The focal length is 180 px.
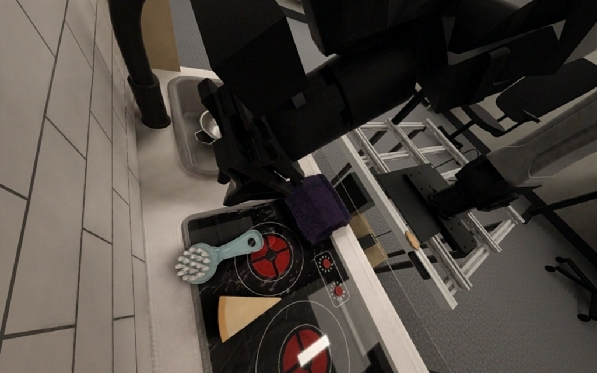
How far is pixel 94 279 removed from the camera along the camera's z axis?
10.4cm

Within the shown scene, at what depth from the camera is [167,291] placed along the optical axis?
0.184 meters

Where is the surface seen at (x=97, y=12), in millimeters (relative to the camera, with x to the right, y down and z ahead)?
(-228, -198, 203)

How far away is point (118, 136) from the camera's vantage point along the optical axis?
0.615ft

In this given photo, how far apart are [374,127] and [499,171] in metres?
0.347

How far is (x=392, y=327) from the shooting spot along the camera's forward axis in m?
0.247

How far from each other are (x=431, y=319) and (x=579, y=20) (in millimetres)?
1348

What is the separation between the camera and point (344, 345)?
212 mm

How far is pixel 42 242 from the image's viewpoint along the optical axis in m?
0.076

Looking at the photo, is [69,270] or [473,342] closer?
[69,270]

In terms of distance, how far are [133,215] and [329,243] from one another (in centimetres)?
24.3

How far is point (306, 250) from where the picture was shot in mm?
255

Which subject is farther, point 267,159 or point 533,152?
point 533,152

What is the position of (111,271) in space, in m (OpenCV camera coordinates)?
(-0.129, 0.058, 0.123)

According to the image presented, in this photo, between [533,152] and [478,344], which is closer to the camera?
[533,152]

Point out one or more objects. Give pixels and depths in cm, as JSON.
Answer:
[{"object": "yellow cheese", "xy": [232, 321], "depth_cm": 15.9}, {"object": "light blue brush", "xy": [197, 271], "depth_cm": 18.5}]

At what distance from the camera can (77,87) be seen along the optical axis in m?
0.129

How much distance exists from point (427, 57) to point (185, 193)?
0.930ft
